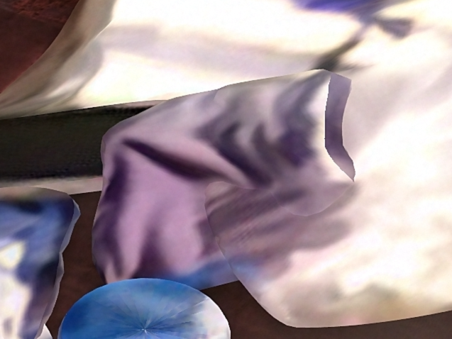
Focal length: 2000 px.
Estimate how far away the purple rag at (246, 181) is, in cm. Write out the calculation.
Real size ≈ 14.1 cm
Endpoints: (97, 207), (353, 163)
Size in pixels = √((353 - 97)² + (207 - 163)²) = 260 px
Depth = focal length · real size / size in pixels = 2000 · 14.1 / 260 = 108.5 cm
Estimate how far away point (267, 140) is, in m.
1.06
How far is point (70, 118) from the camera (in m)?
1.17
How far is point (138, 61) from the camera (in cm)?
119.4
